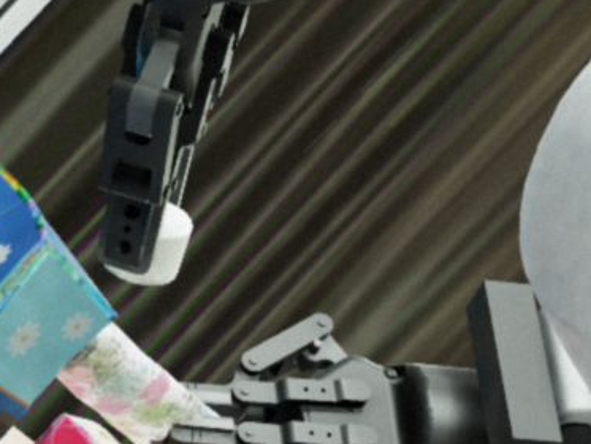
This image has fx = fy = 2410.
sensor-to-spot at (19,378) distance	80.2 centimetres.
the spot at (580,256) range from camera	46.7 centimetres.
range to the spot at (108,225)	93.1 centimetres.
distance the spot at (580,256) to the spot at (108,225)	48.1 centimetres.
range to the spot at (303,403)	118.2 centimetres.
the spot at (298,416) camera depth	118.6 centimetres.
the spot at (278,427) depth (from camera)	117.0 centimetres.
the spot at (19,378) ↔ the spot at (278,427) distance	38.0 centimetres.
